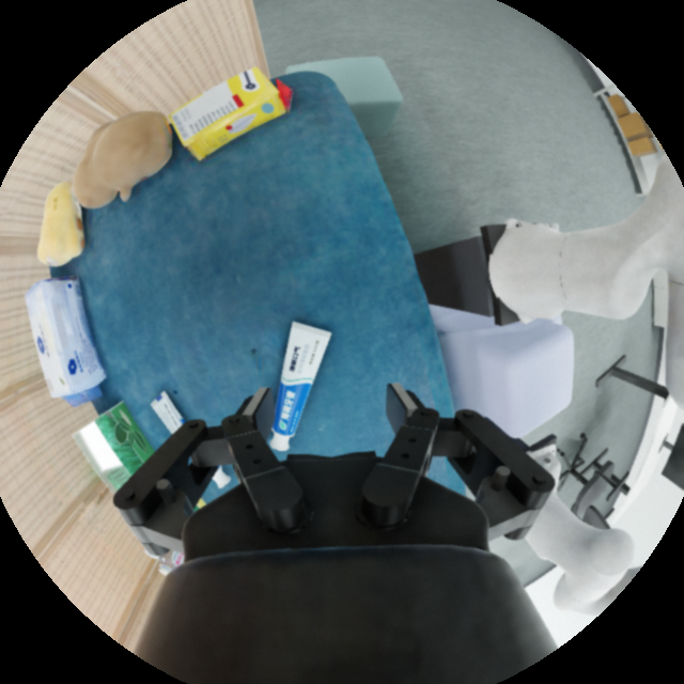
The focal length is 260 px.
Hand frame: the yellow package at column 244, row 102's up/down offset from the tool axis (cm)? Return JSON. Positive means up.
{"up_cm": 36.3}

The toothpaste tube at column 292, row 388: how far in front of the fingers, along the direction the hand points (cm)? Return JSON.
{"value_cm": 20.6}

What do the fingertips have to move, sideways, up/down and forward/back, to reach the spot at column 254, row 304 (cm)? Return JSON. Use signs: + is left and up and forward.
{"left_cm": 10.7, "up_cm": 4.3, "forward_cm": 23.2}

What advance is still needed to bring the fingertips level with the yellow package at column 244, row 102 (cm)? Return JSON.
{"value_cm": 18.6}

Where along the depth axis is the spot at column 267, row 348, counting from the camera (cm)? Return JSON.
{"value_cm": 37.7}

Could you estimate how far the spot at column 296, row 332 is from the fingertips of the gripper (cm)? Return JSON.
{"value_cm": 22.8}

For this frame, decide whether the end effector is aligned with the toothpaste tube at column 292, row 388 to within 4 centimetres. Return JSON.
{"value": false}

